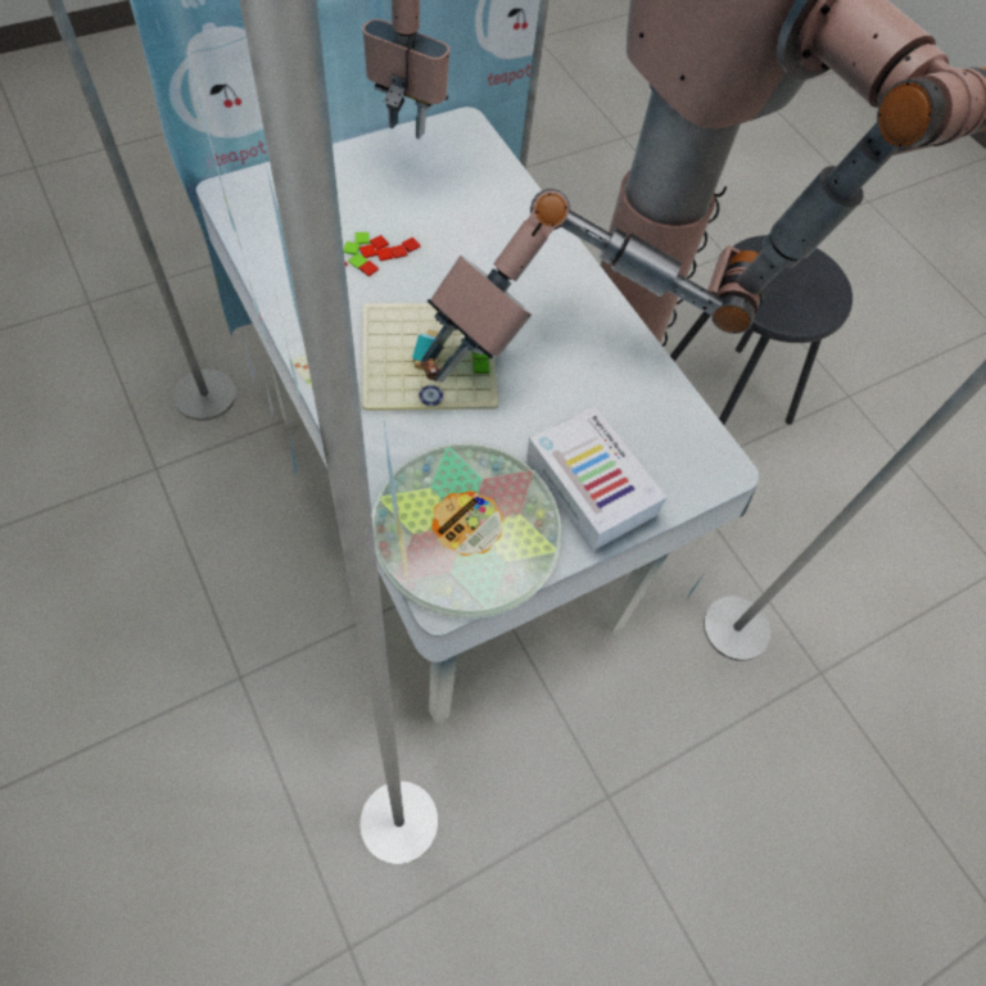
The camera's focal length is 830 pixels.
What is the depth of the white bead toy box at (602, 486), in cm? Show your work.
Real size ≈ 19.6 cm
Opposite edges: (558, 423), (632, 528)
Apparent size = √((632 - 558)² + (528 - 423)²) = 128 px
Depth = focal length × real size / apparent size = 830 × 19.6 / 128 = 127.1 cm
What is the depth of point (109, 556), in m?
1.964
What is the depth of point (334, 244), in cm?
31.4
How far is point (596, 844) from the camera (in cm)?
173.8
